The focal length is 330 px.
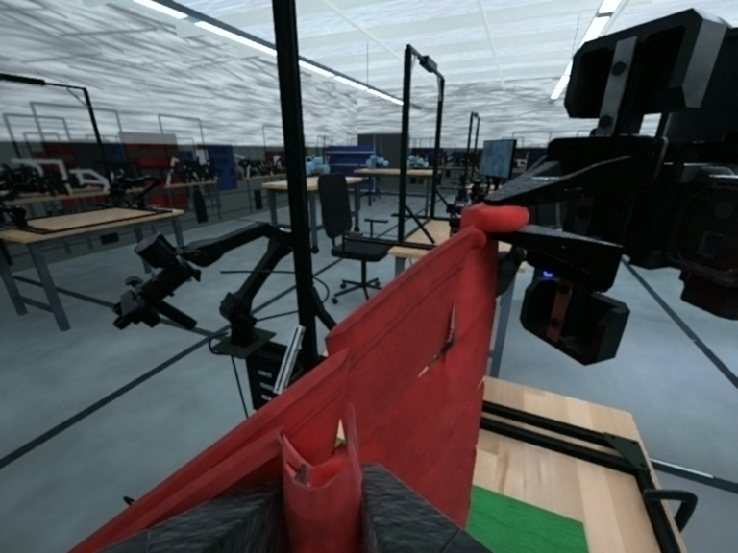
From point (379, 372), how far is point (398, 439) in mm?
59

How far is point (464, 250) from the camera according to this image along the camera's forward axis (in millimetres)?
149

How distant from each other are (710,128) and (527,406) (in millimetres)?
720

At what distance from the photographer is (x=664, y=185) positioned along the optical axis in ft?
0.577

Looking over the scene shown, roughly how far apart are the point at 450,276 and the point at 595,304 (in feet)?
0.422

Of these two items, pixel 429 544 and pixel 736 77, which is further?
pixel 736 77

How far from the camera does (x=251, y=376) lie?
0.978m

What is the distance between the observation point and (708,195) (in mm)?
161

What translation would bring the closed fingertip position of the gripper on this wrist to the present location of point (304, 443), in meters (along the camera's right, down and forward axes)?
(-0.013, 0.008, 0.030)

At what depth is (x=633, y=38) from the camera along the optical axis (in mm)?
162

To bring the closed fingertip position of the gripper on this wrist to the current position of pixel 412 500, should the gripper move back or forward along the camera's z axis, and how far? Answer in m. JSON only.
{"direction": "back", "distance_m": 0.024}

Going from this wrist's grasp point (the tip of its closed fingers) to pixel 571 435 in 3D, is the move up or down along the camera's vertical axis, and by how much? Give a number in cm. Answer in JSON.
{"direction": "down", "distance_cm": 29.2}

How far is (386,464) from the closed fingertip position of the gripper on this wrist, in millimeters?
105

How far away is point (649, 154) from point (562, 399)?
2.654ft

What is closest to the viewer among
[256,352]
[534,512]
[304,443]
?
[304,443]

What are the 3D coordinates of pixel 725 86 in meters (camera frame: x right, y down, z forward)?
(0.212, -0.113, 0.193)

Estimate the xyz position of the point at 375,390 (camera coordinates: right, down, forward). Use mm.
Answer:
(3, 46, 132)

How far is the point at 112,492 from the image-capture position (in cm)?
133.8

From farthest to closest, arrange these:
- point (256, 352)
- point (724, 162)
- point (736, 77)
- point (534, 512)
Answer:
point (256, 352) > point (534, 512) > point (724, 162) > point (736, 77)

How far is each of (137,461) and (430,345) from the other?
1.876 metres

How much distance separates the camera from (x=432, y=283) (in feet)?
0.464

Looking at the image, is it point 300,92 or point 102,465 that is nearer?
point 300,92

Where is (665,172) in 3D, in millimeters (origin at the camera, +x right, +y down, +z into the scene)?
(159, -56, 175)

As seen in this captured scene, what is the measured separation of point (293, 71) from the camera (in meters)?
0.614

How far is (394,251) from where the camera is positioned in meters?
1.967

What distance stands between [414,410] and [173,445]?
6.015ft

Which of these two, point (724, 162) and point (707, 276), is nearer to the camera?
point (707, 276)
